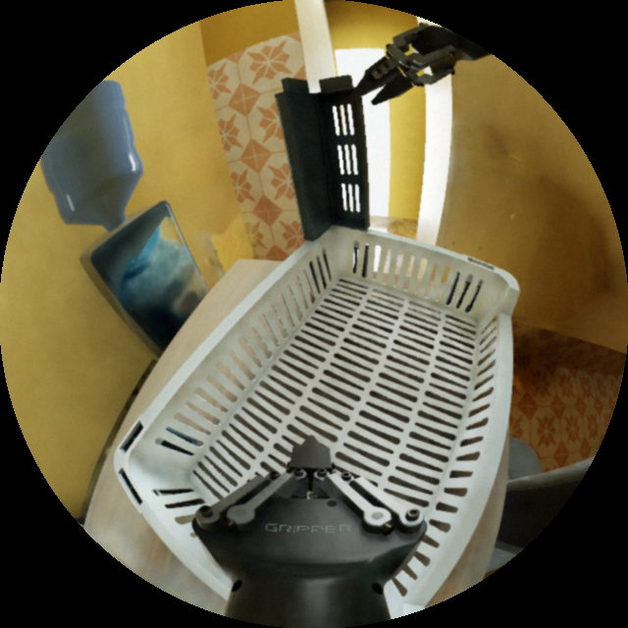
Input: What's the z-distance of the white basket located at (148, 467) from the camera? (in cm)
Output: 12.5 cm
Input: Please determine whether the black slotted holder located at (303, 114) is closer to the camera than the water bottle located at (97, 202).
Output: yes
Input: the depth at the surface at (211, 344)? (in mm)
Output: 185 mm
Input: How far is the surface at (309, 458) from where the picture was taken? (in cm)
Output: 11.2 cm
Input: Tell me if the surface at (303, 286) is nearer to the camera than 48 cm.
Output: yes
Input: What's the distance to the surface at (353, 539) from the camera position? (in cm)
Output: 4.7 cm
